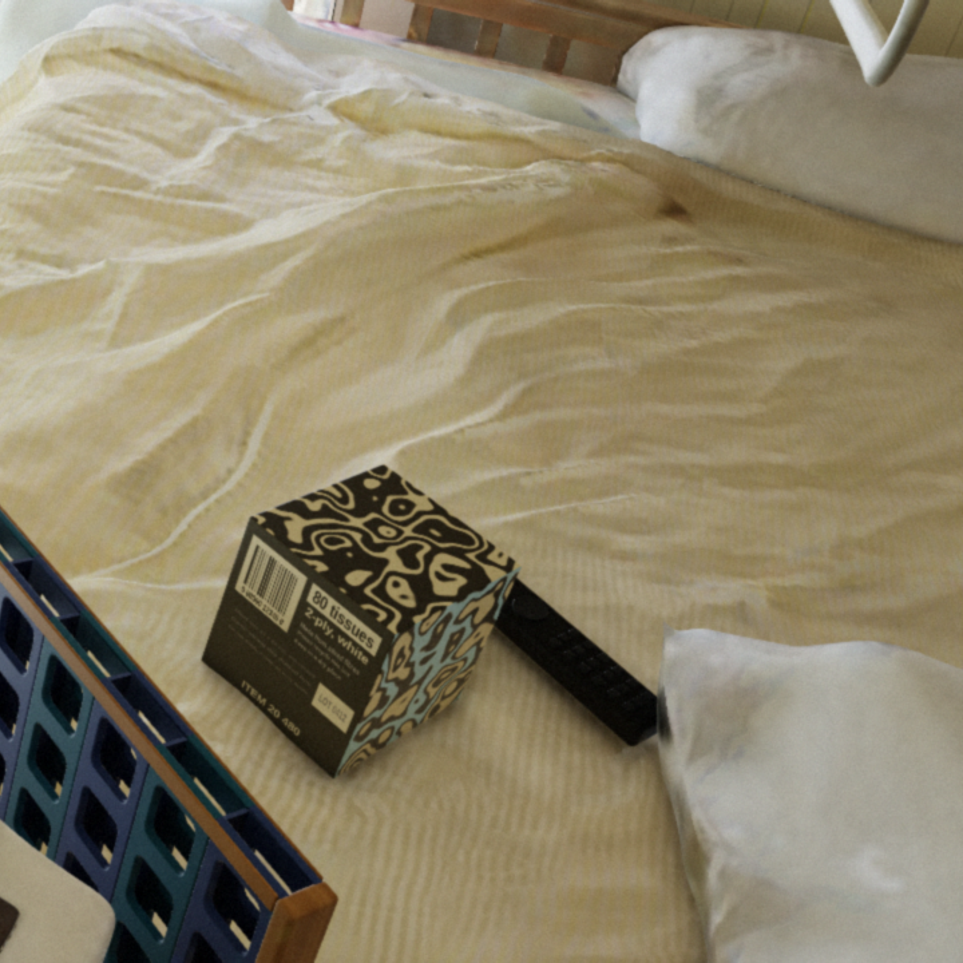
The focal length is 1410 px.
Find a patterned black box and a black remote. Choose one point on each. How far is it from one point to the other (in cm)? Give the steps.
Patterned black box: at (327, 618), depth ≈ 78.1 cm
Black remote: at (627, 716), depth ≈ 87.2 cm
Gap in the image plane ≈ 20.0 cm
Depth gap = 87.2 - 78.1 = 9.1 cm
Straight-line distance = √(gap in the image plane² + depth gap²) = √(20.0² + 9.1²) = 22.0 cm
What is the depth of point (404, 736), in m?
0.855
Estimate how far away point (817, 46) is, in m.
1.820
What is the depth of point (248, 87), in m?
1.599
